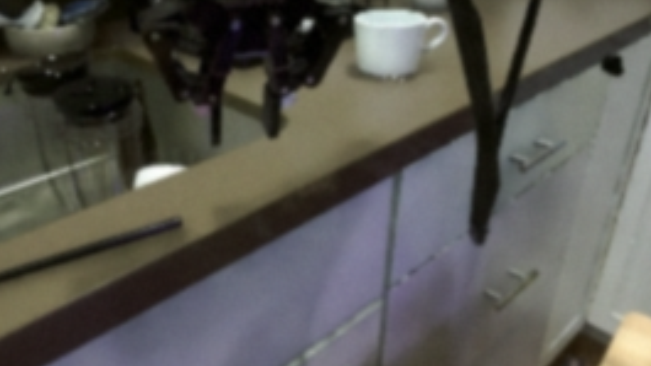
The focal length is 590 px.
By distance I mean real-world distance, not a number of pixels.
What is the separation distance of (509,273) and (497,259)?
7.4 cm

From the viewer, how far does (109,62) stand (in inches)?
34.22

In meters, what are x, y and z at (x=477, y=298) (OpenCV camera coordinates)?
(0.216, 0.167, 0.967)

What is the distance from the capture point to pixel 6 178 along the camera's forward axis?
2.640ft

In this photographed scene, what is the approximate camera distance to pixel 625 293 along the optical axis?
5.067 ft

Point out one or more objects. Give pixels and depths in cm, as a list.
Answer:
- drawer [443,327]: 90.3 cm

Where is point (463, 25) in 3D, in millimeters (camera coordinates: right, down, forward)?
(55, -67, 256)

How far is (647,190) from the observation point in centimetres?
141.4

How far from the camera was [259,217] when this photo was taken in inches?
19.16

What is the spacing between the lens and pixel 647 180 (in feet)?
4.611

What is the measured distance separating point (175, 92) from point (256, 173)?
0.576 feet

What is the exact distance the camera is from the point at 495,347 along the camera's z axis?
1.125m

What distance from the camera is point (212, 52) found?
0.372m
